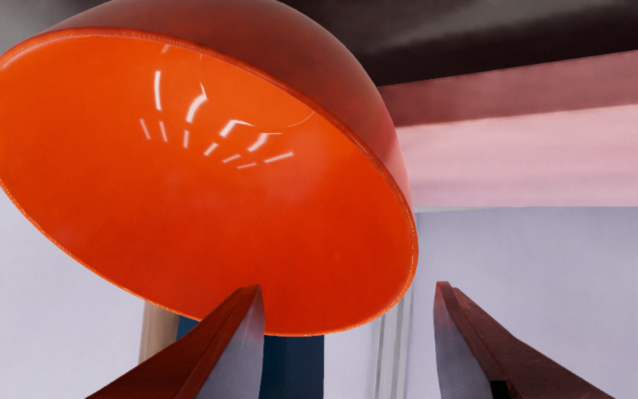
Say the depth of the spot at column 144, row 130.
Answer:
approx. 20.1 cm
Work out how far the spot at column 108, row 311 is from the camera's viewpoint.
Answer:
approx. 61.1 cm
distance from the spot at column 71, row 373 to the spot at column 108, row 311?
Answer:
approx. 6.5 cm
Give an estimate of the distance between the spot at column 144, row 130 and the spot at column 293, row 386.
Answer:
approx. 16.2 cm
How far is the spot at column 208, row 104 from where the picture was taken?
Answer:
approx. 20.3 cm
